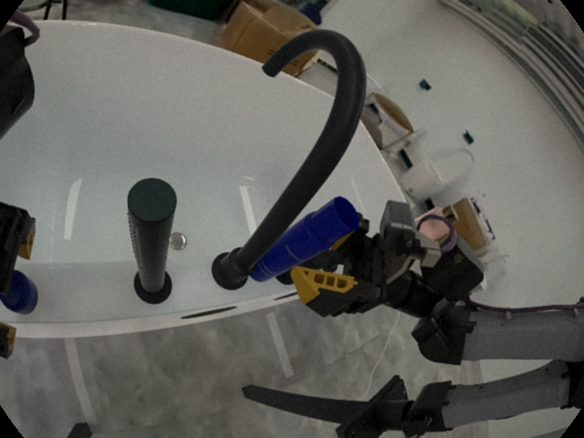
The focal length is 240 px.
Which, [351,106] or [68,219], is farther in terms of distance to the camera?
[68,219]

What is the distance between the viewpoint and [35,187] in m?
0.409

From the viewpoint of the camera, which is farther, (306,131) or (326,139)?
(306,131)

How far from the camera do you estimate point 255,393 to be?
2.065 ft

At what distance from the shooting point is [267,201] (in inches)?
43.41

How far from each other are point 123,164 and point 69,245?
14.16 inches

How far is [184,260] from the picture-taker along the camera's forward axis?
0.933 feet

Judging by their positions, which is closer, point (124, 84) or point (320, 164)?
point (320, 164)

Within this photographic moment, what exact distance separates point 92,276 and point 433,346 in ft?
1.343

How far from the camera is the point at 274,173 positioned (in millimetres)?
1137

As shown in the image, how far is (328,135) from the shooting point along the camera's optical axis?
17.2 cm

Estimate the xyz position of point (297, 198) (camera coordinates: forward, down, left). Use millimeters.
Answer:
(201, -17, -5)

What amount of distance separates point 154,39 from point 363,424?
1038 millimetres

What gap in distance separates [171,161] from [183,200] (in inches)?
6.48

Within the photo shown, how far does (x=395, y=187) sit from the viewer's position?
0.889 m

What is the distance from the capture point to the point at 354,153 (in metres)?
0.993

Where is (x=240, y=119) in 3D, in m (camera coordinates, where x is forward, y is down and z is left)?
(0.845, -0.379, 0.197)
